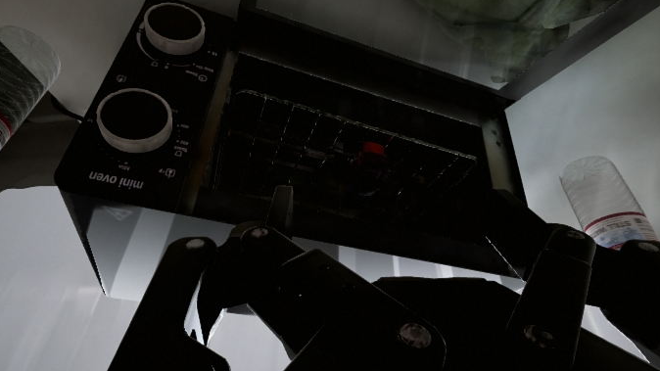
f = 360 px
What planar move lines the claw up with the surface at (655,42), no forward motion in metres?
Roughly 0.288m to the right and 0.061m up.
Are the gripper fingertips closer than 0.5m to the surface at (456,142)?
Yep.
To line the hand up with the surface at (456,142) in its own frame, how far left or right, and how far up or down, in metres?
Go 0.123m to the right and 0.045m down.
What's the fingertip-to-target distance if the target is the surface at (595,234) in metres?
My estimate: 0.388m.
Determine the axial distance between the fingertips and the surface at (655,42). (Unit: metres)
0.203m.
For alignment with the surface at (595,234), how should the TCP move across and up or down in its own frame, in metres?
You'd move 0.294m to the right and 0.151m down.
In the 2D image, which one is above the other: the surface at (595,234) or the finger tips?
The finger tips appear above the surface at (595,234) in the 2D image.
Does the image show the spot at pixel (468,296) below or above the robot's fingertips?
In the image, the spot at pixel (468,296) is below the robot's fingertips.
